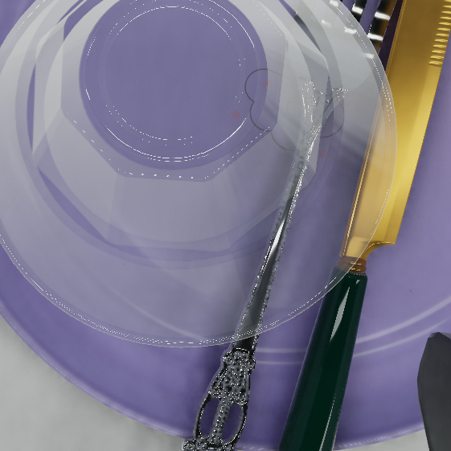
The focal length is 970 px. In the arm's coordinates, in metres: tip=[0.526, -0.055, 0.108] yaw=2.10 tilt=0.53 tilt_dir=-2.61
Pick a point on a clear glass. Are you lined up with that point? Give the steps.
Clear glass: at (139, 70)
Where the gripper would land: (136, 128)
Error right in the image ~ 0.002 m
Error up in the image ~ 0.016 m
Image right, in the arm's axes = (cos(yaw), sin(yaw)) = (cos(2.10), sin(2.10)) = (-0.505, 0.863)
Image up, in the arm's axes = (-sin(yaw), cos(yaw)) = (-0.863, -0.505)
Move = error right * image right + error up * image up = 0.002 * (-0.505, 0.863) + 0.016 * (-0.863, -0.505) = (-0.015, -0.006) m
New position = tip + move = (0.526, -0.055) + (-0.015, -0.006) = (0.511, -0.061) m
Length of the move = sqrt((-0.015)**2 + (-0.006)**2) = 0.016 m
Lined up (within 0.02 m)? 0.016 < 0.02, so yes
